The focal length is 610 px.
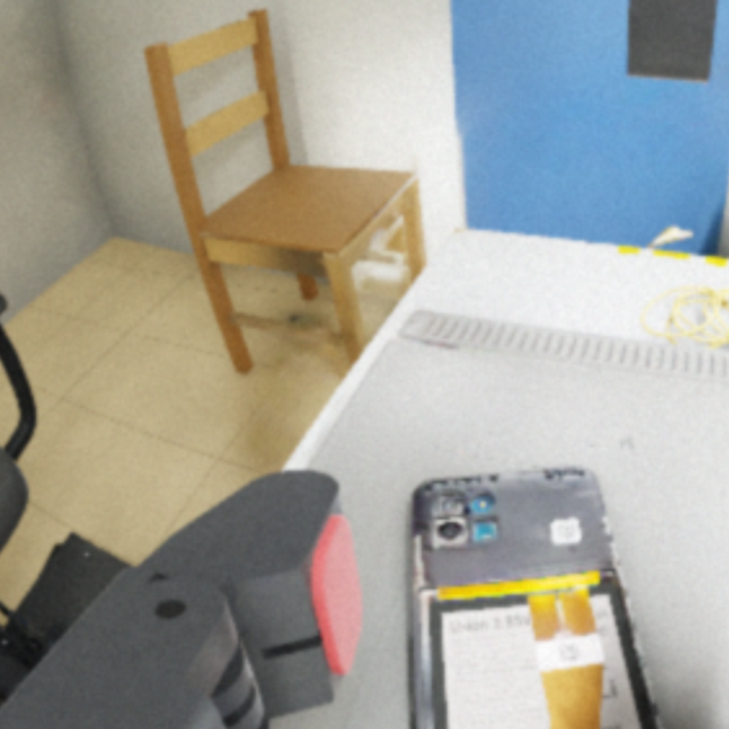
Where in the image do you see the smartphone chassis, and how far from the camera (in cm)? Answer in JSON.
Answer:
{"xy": [541, 598], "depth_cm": 19.2}

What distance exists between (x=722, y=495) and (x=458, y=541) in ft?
0.353

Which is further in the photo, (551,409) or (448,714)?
(551,409)

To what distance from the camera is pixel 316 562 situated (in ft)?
0.405

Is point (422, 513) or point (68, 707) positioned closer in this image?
point (68, 707)

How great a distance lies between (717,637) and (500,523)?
0.090 meters

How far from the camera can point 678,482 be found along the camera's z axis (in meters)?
0.221

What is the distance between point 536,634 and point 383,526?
0.077 metres

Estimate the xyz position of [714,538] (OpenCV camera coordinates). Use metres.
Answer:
(0.127, 0.070, 0.197)

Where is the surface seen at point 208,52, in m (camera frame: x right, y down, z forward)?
(-0.418, -0.716, 1.318)

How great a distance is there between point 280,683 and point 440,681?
78 millimetres

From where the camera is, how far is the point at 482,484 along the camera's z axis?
23.5 centimetres

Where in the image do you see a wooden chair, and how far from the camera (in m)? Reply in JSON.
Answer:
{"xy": [360, 205], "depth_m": 1.403}

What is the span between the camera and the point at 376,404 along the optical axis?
29.3 centimetres

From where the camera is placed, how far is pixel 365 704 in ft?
0.602

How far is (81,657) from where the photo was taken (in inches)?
3.49

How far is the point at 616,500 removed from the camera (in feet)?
0.732

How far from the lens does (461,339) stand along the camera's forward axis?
0.316 m

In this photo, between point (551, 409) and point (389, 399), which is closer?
point (551, 409)
